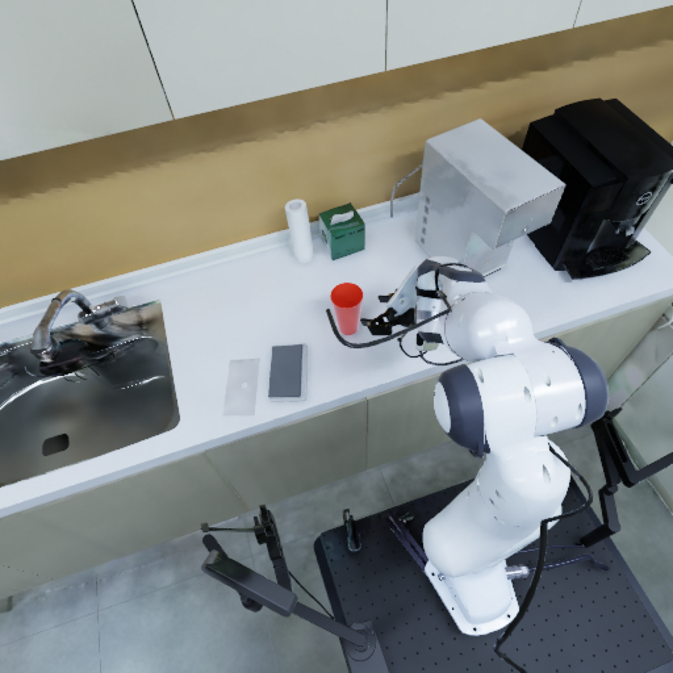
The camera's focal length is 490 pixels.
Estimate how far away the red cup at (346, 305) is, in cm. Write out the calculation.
Physical size: about 15.3 cm
Edge pixels: (346, 282), (346, 335)
Size in pixels = 335 - 282 = 53 px
Depth = focal length * physical size / size in pixels = 490 * 15.3 / 53 = 141.5 cm
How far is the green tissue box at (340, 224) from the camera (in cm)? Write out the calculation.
Physical size: about 15.1 cm
Edge pixels: (334, 207), (350, 253)
Size in pixels = sqrt((350 - 334)^2 + (253 - 207)^2) = 49 px
Depth = focal length * physical size / size in pixels = 490 * 15.1 / 49 = 151.0 cm
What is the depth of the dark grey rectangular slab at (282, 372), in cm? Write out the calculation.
Physical size: about 10.1 cm
Edge pixels: (269, 372), (307, 372)
Size in pixels = 307 - 269 = 38 px
Depth = focal length * physical size / size in pixels = 490 * 10.1 / 38 = 130.2 cm
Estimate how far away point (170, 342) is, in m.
1.426
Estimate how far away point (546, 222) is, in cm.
123.9
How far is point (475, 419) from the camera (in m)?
0.599
